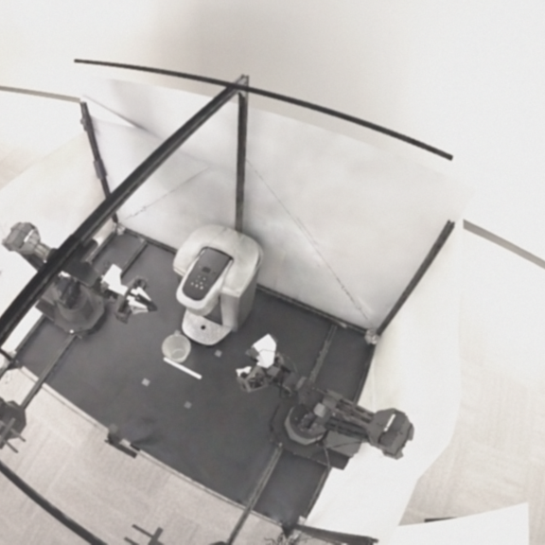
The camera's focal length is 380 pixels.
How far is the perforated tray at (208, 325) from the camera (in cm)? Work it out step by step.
Actual size ≈ 15.4 cm
Edge pixels: (183, 321), (222, 338)
Apparent size = √((222 − 183)² + (338 − 321)²) = 43 px
Depth = focal length × actual size / apparent size = 380 × 15.4 / 43 = 136.1 cm
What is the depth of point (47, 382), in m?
1.23
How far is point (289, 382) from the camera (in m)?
0.93
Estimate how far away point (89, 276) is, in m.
0.50
